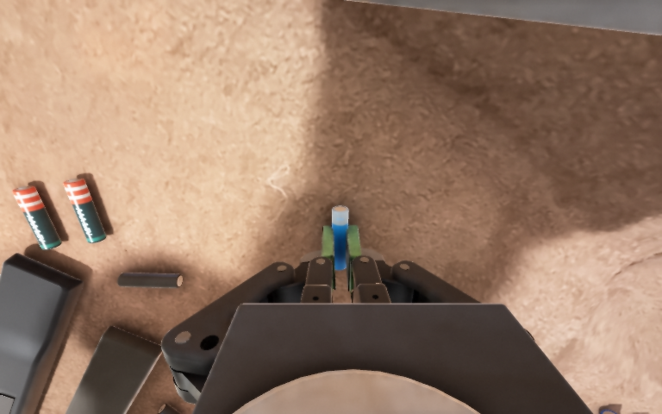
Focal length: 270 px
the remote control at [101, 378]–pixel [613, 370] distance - 42 cm
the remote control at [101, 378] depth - 23 cm
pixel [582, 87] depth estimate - 13 cm
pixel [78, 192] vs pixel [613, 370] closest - Pixel [78, 192]
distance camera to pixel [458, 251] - 20 cm
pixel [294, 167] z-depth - 17 cm
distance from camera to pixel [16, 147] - 17 cm
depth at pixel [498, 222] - 19 cm
